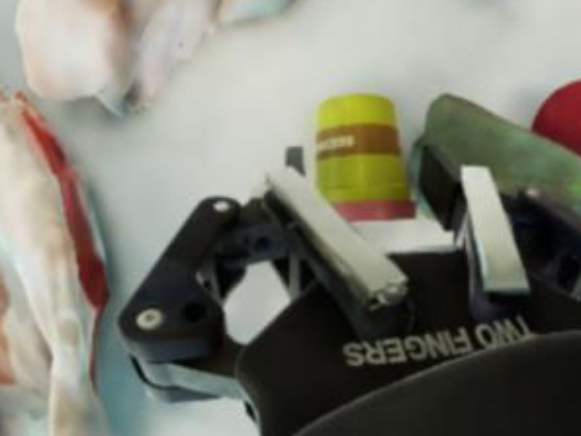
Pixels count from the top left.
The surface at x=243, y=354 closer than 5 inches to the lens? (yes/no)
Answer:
Yes.
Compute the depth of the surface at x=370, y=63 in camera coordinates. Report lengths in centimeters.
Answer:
About 19.8 centimeters.
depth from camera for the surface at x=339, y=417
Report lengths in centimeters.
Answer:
About 4.7 centimeters.
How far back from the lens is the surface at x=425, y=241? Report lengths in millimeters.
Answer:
About 208 millimeters.
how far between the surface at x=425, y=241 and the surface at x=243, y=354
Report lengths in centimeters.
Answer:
About 15.5 centimeters.
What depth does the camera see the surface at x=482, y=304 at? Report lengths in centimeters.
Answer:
About 7.6 centimeters.
